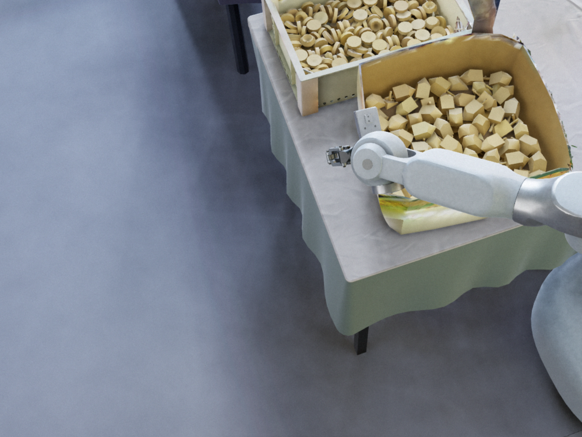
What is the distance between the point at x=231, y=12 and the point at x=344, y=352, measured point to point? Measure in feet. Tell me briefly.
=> Just about 4.0 feet.
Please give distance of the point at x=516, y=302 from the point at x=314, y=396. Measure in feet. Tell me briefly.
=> Looks like 2.3 feet.
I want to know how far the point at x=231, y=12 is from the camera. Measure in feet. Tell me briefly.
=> Looks like 8.5 feet.
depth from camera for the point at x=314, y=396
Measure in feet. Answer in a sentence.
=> It's about 7.4 feet away.
